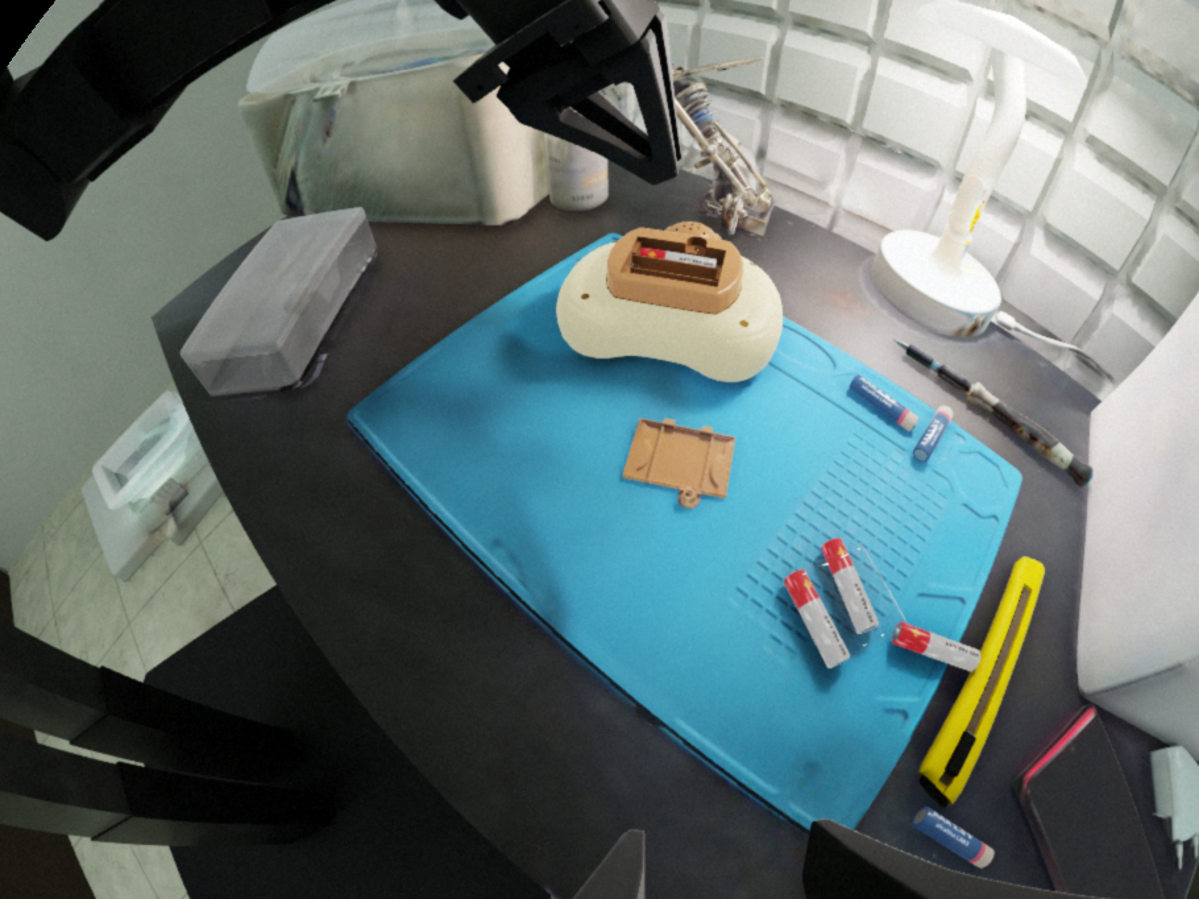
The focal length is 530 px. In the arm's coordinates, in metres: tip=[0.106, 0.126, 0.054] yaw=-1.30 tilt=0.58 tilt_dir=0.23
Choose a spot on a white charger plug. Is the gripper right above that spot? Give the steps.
White charger plug: at (1170, 777)
Spot straight below the gripper: (674, 813)
Offset right in the image ≈ 0.260 m
Offset up in the image ≈ -0.038 m, after correcting for the viewing angle (in raw pixels, the point is above the landing spot)
Image right, in the arm's axes = (cos(yaw), sin(yaw)) = (cos(-1.30), sin(-1.30)) = (0.267, -0.964)
Image up, in the arm's axes = (-sin(yaw), cos(yaw)) = (0.964, 0.267)
Move = offset right * image right + offset up * image up = 0.260 * (0.267, -0.964) + (-0.038) * (0.964, 0.267) = (0.033, -0.261) m
Goal = tip + move = (0.106, 0.126) + (0.033, -0.261) = (0.139, -0.135) m
Length of the move = sqrt(0.033^2 + (-0.261)^2) = 0.263 m
Lined up (within 0.02 m)? 0.263 >= 0.02, so no
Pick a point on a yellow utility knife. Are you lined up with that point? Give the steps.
Yellow utility knife: at (966, 726)
Spot straight below the gripper: (674, 813)
Offset right in the image ≈ 0.124 m
Offset up in the image ≈ 0.021 m
Image right, in the arm's axes = (cos(yaw), sin(yaw)) = (cos(-1.30), sin(-1.30)) = (0.267, -0.964)
Image up, in the arm's axes = (-sin(yaw), cos(yaw)) = (0.964, 0.267)
Move = offset right * image right + offset up * image up = 0.124 * (0.267, -0.964) + 0.021 * (0.964, 0.267) = (0.053, -0.114) m
Goal = tip + move = (0.106, 0.126) + (0.053, -0.114) = (0.159, 0.012) m
Length of the move = sqrt(0.053^2 + (-0.114)^2) = 0.126 m
Lined up (within 0.02 m)? 0.126 >= 0.02, so no
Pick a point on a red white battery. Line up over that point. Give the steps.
Red white battery: at (957, 654)
Spot straight below the gripper: (674, 813)
Offset right in the image ≈ 0.124 m
Offset up in the image ≈ 0.054 m
Image right, in the arm's axes = (cos(yaw), sin(yaw)) = (cos(-1.30), sin(-1.30)) = (0.267, -0.964)
Image up, in the arm's axes = (-sin(yaw), cos(yaw)) = (0.964, 0.267)
Move = offset right * image right + offset up * image up = 0.124 * (0.267, -0.964) + 0.054 * (0.964, 0.267) = (0.085, -0.105) m
Goal = tip + move = (0.106, 0.126) + (0.085, -0.105) = (0.191, 0.021) m
Length of the move = sqrt(0.085^2 + (-0.105)^2) = 0.135 m
Already lined up (within 0.02 m)? 0.135 >= 0.02, so no
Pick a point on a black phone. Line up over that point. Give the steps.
Black phone: at (1112, 861)
Spot straight below the gripper: (674, 813)
Offset right in the image ≈ 0.212 m
Offset up in the image ≈ -0.068 m
Image right, in the arm's axes = (cos(yaw), sin(yaw)) = (cos(-1.30), sin(-1.30)) = (0.267, -0.964)
Image up, in the arm's axes = (-sin(yaw), cos(yaw)) = (0.964, 0.267)
Move = offset right * image right + offset up * image up = 0.212 * (0.267, -0.964) + (-0.068) * (0.964, 0.267) = (-0.009, -0.223) m
Goal = tip + move = (0.106, 0.126) + (-0.009, -0.223) = (0.097, -0.097) m
Length of the move = sqrt((-0.009)^2 + (-0.223)^2) = 0.223 m
Already lined up (within 0.02 m)? 0.223 >= 0.02, so no
